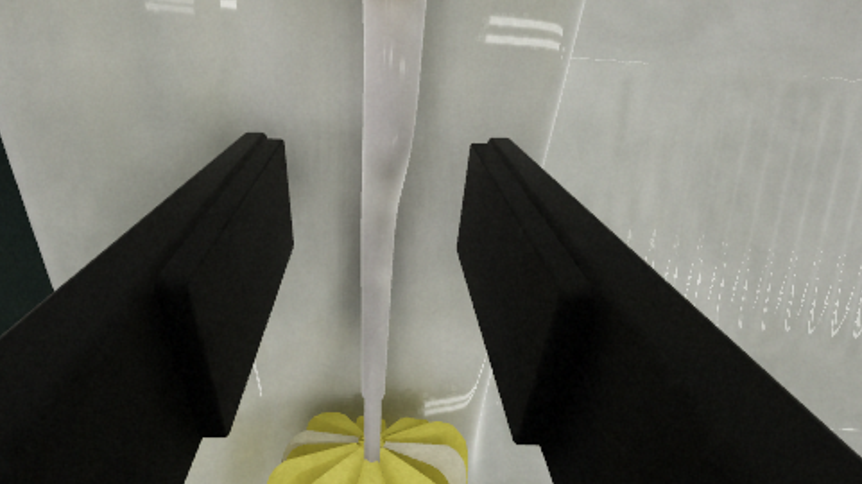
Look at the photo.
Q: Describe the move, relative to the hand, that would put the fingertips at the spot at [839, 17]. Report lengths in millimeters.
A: The end effector reaches the spot at [839, 17] with its fingertips after moving 222 millimetres right, 24 millimetres up and 152 millimetres forward.
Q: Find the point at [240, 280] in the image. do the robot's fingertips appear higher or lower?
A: In the image, the robot's fingertips appear higher than the point at [240, 280].
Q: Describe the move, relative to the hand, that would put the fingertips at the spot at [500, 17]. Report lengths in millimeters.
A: The end effector reaches the spot at [500, 17] with its fingertips after moving 27 millimetres right, 29 millimetres up and 32 millimetres forward.
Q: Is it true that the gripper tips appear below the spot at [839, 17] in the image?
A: Yes.
